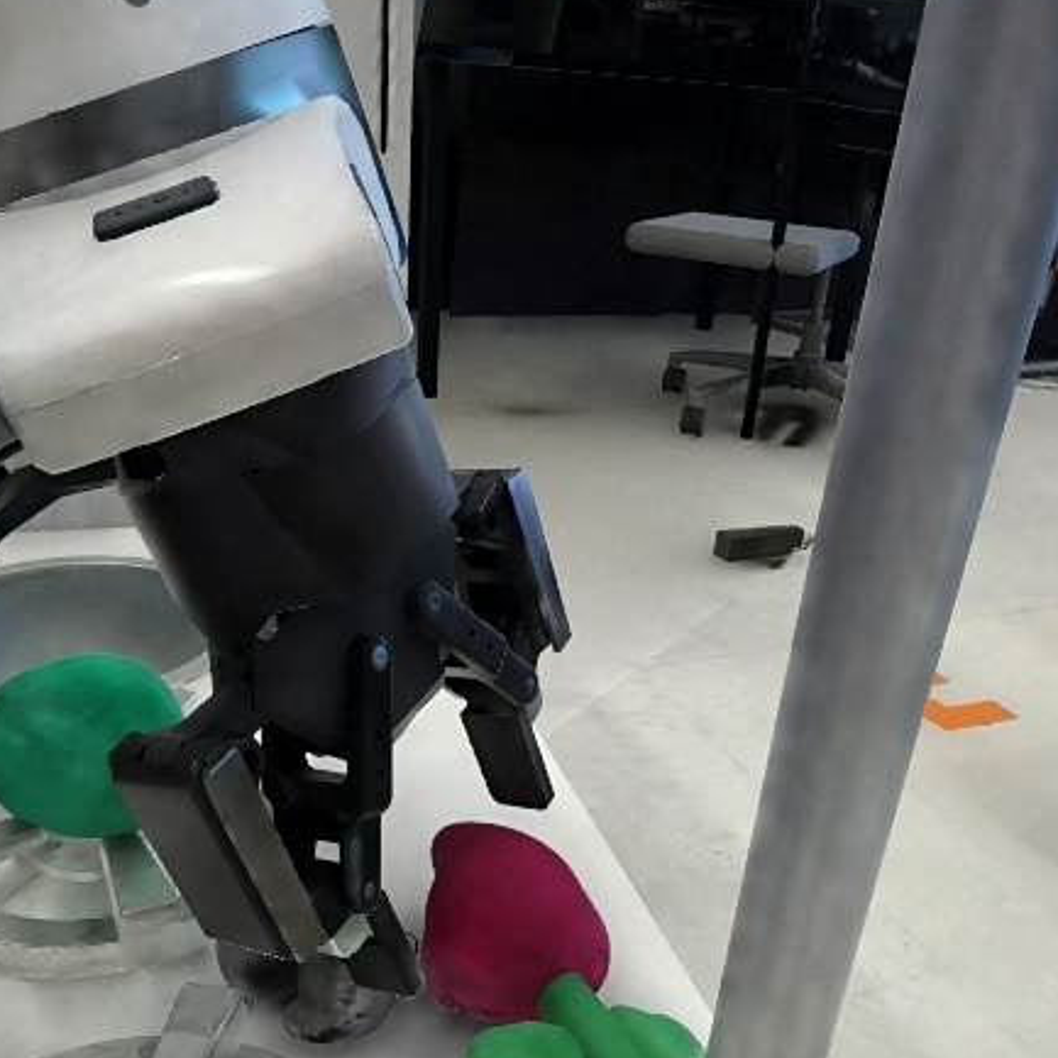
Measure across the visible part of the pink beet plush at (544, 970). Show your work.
Actual span ~ 4.7 cm
Edges: (479, 1018), (606, 926)
Apparent span = sqrt((606 - 479)**2 + (1018 - 926)**2) = 157 px
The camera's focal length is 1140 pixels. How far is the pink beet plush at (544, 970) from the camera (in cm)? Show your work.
Depth = focal length * actual span / apparent span = 1140 * 4.7 / 157 = 34.1 cm
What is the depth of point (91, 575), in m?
0.614
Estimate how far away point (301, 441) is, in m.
0.232
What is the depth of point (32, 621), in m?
0.606
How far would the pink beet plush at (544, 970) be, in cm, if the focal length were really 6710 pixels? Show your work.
Depth = focal length * actual span / apparent span = 6710 * 4.7 / 157 = 200.9 cm
